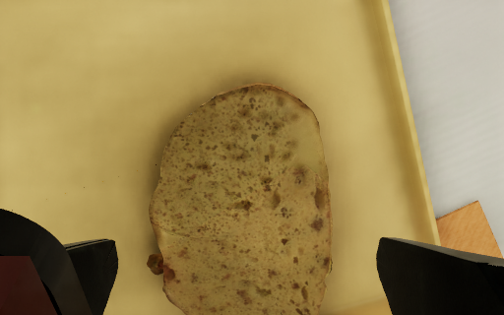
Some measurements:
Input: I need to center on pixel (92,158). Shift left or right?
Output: For alignment with pixel (92,158), the direction of travel is left.
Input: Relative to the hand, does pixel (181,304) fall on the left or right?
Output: To reach pixel (181,304), the hand has to go left.
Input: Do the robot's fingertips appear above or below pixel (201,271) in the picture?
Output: In the picture, the robot's fingertips are above pixel (201,271).
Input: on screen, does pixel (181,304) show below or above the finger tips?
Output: Pixel (181,304) appears below the finger tips in the camera image.
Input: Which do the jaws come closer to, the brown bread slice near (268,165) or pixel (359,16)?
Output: Comparing the brown bread slice near (268,165) with pixel (359,16), the fingertips are nearer to the brown bread slice near (268,165).
